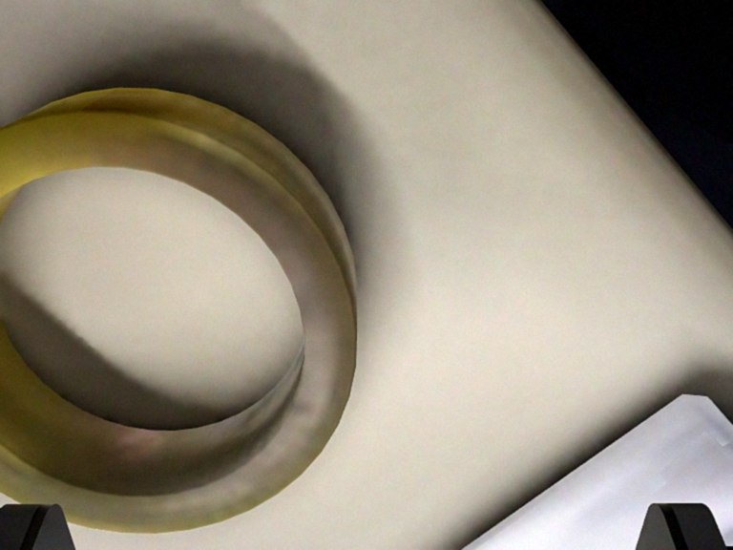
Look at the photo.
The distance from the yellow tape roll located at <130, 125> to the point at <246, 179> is 2.2 cm.
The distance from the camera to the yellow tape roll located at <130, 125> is 14.4 cm.
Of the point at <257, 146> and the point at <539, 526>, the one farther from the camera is the point at <539, 526>.
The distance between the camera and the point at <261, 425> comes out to 18.0 cm.
